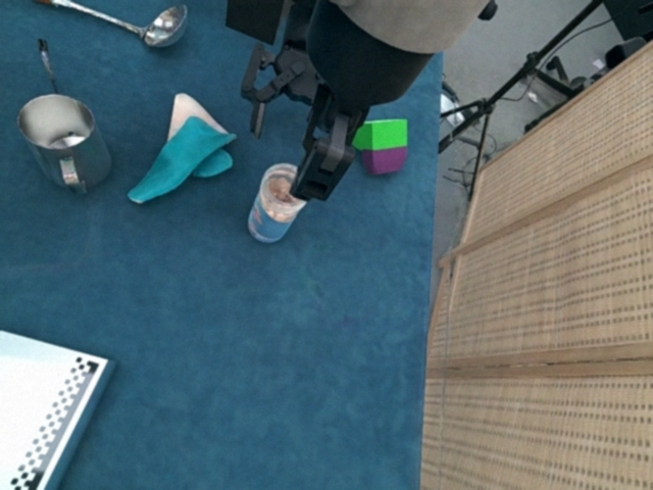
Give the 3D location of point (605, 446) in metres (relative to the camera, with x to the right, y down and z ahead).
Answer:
(0.491, 0.354, 0.638)

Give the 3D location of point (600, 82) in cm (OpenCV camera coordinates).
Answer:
(90.4, -53.7, 119.6)

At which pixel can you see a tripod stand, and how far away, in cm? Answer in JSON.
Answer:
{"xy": [486, 107], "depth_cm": 123.5}

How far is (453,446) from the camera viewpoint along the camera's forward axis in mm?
941

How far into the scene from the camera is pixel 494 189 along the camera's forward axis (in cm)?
146.2

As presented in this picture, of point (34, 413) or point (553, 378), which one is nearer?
point (34, 413)

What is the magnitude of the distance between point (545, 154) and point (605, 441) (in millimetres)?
951

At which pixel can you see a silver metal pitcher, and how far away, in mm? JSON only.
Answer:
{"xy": [69, 156], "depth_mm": 367}

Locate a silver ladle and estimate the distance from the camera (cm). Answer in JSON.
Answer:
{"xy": [164, 23], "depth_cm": 52.4}

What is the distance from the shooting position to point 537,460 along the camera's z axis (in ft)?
2.389

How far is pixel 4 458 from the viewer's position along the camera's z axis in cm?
29.0

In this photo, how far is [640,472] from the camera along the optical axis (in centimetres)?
57.3

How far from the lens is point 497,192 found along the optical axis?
1.427 metres

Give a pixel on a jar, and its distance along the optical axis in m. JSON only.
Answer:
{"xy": [264, 228], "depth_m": 0.430}

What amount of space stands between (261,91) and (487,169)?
1.445 m

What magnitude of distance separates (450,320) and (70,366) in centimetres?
116.7

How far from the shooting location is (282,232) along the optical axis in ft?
1.465

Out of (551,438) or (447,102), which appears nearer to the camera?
(551,438)

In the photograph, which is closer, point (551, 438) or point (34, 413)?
point (34, 413)

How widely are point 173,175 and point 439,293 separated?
3.900ft

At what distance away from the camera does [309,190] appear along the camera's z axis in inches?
10.47

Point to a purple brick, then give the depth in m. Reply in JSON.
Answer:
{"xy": [387, 158], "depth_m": 0.545}
